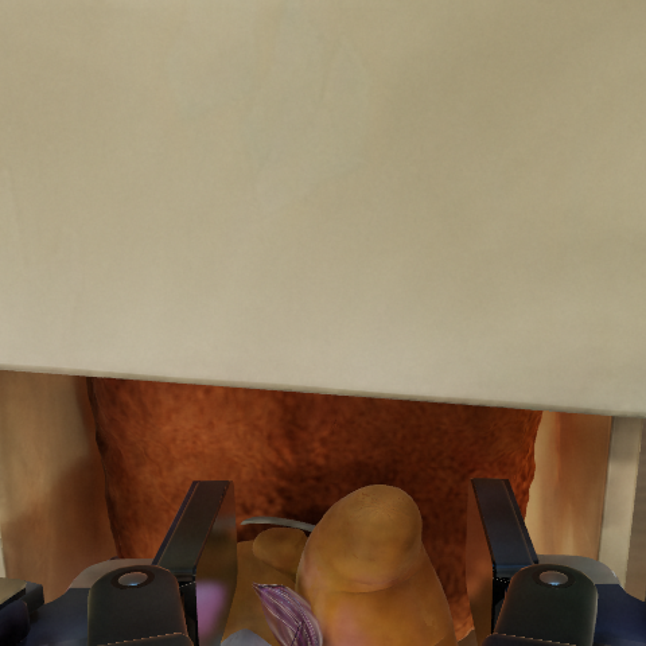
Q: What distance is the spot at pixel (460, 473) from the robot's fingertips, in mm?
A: 28 mm.
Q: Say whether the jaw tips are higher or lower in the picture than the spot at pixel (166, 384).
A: Lower.
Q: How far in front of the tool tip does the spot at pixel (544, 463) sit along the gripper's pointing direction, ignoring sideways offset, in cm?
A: 3.9 cm.
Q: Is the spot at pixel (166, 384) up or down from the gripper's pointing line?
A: Up.
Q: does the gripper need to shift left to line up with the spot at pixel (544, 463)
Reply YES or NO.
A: NO.
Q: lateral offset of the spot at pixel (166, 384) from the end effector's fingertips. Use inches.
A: Left: 1.4 in.
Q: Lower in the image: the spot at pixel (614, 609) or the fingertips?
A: The spot at pixel (614, 609).
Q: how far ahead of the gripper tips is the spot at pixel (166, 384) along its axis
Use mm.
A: 11 mm.
